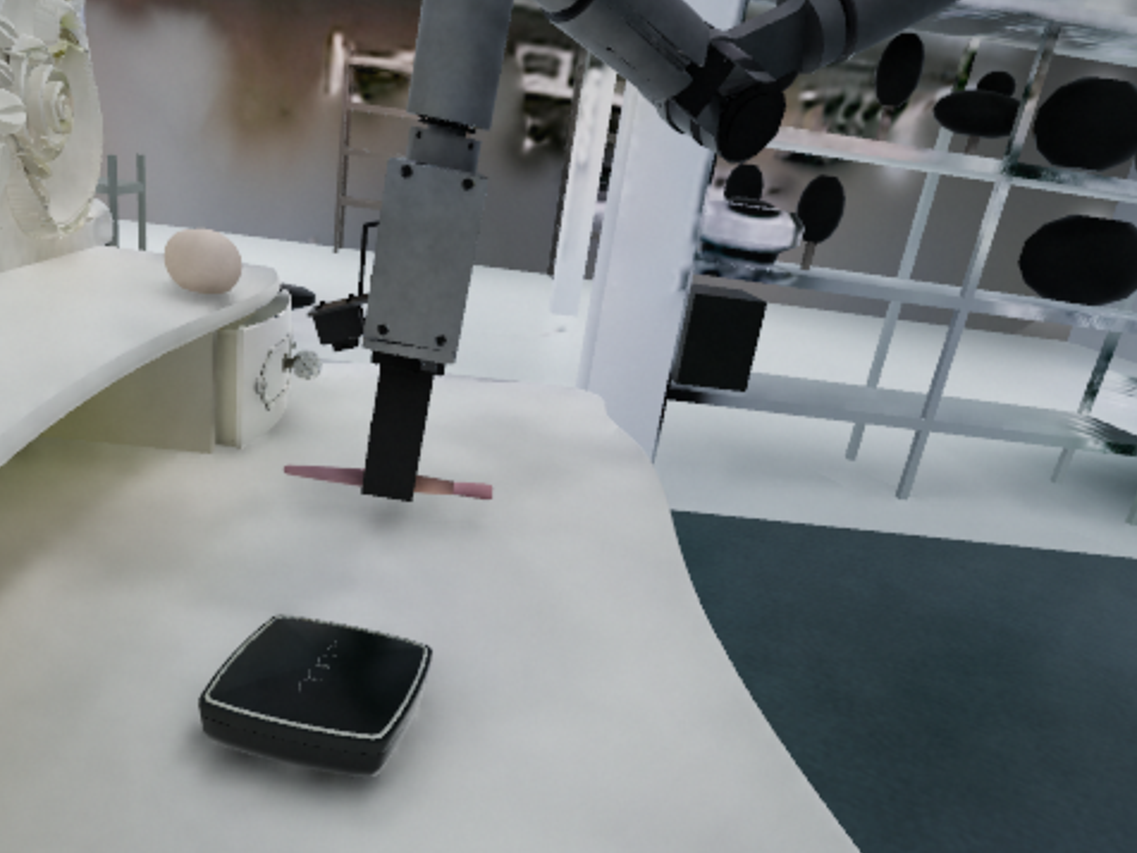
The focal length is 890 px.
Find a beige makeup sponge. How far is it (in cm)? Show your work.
Location: (189, 254)
Edge pixels: (164, 261), (240, 261)
Size in pixels = 240 - 164 = 76 px
True size ≈ 4.5 cm
Distance = focal length · true size / size in pixels = 890 · 4.5 / 76 = 52.7 cm
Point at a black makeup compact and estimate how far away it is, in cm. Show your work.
Location: (302, 715)
Edge pixels: (218, 669), (412, 717)
Size in pixels = √((412 - 218)² + (717 - 669)²) = 200 px
True size ≈ 7.0 cm
Distance = focal length · true size / size in pixels = 890 · 7.0 / 200 = 31.1 cm
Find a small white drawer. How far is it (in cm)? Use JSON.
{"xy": [240, 393], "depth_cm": 56.1}
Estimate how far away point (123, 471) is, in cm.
51.6
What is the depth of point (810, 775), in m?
1.60
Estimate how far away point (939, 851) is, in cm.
145.5
